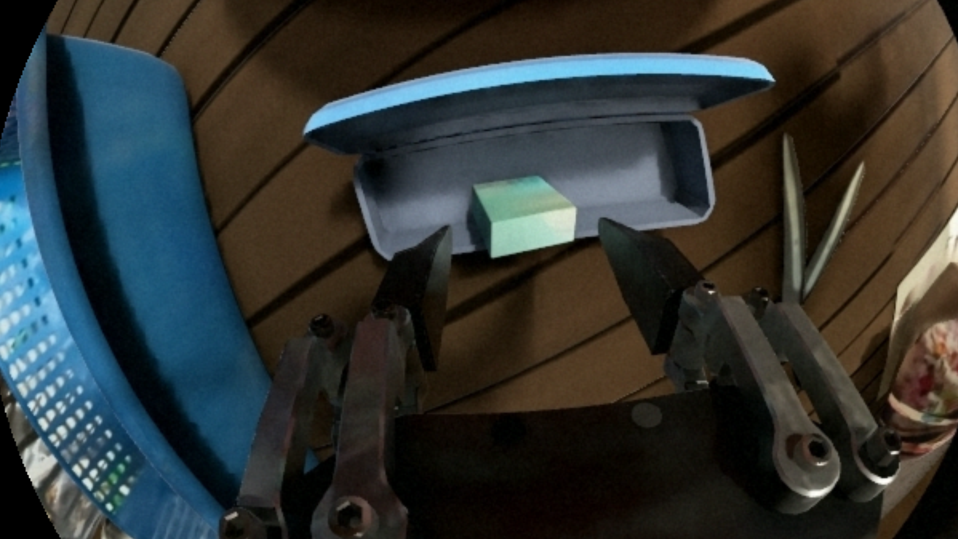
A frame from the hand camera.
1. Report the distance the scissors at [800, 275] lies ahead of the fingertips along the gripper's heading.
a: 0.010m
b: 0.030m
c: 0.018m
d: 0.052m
b
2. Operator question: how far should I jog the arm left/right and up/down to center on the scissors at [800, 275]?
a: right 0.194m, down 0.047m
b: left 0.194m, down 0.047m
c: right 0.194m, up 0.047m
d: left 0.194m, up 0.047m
a
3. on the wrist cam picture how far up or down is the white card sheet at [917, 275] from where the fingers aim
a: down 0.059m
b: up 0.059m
a
